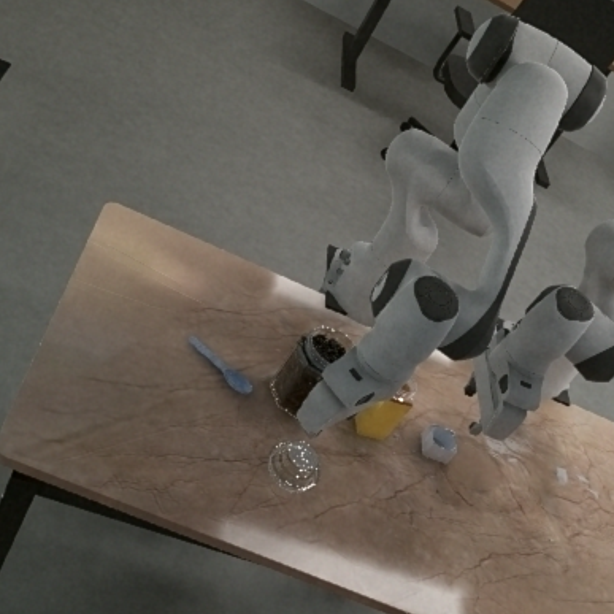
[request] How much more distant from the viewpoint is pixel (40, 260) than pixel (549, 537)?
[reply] 0.94 meters
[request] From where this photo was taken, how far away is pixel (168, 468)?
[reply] 1.25 meters
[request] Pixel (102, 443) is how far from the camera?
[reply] 1.23 meters
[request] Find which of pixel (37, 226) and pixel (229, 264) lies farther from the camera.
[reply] pixel (37, 226)
